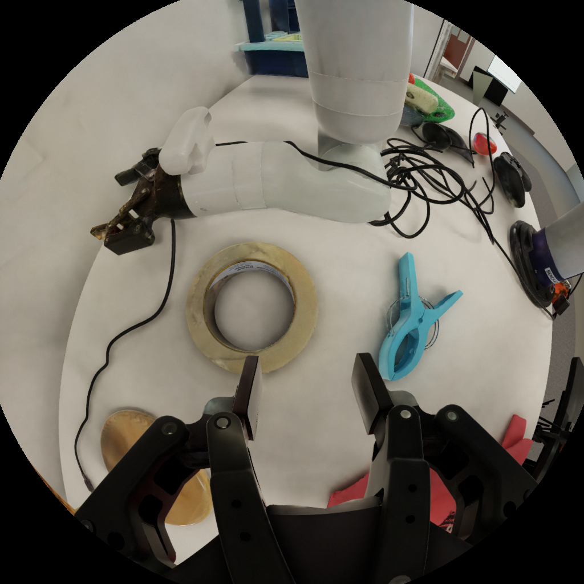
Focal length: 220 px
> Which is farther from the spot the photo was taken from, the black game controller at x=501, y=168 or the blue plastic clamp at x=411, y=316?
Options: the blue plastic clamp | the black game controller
the black game controller
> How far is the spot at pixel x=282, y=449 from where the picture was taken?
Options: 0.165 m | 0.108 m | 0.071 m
0.165 m
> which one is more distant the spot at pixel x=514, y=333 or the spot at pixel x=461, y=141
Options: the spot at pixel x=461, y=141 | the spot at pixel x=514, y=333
the spot at pixel x=461, y=141
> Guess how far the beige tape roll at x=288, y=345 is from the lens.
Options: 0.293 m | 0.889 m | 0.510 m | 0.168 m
0.168 m
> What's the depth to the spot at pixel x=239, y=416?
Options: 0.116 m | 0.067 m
0.067 m
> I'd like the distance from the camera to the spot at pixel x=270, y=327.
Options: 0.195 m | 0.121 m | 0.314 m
0.195 m
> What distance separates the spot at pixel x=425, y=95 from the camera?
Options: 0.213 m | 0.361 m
0.213 m
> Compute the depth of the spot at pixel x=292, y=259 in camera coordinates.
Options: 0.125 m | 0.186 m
0.186 m
